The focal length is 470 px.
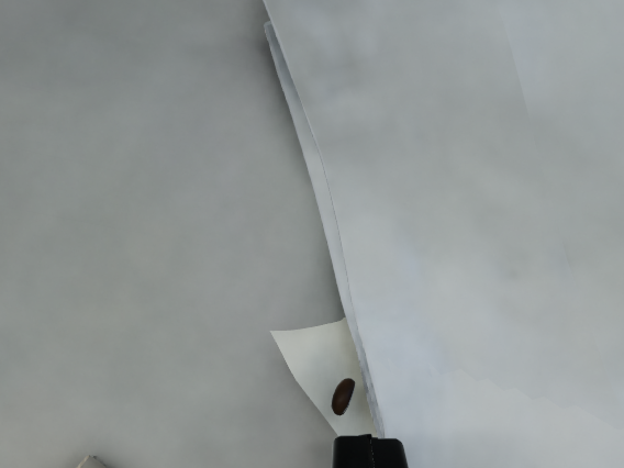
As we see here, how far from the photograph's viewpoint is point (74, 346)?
0.15 metres

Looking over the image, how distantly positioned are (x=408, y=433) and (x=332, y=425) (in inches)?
1.20

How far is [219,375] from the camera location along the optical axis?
0.15 meters

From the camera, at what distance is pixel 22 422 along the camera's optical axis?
0.16 m

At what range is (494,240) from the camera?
0.431ft

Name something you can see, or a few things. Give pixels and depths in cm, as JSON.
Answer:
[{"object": "coffee bean", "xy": [347, 387], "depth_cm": 12.6}]

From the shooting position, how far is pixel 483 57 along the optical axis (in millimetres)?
116

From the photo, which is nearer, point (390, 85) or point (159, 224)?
point (390, 85)

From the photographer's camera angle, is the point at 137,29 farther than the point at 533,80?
Yes

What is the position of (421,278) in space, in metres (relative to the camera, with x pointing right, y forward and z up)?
(0.032, 0.136, -0.013)

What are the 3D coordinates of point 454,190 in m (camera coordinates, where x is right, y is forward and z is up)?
(0.041, 0.131, 0.012)

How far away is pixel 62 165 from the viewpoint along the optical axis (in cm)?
14.5

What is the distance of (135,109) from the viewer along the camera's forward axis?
141mm

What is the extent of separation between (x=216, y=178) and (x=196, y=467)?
9.4 centimetres

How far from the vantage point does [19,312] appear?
0.502 ft

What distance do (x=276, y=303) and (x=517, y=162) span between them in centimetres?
8.2
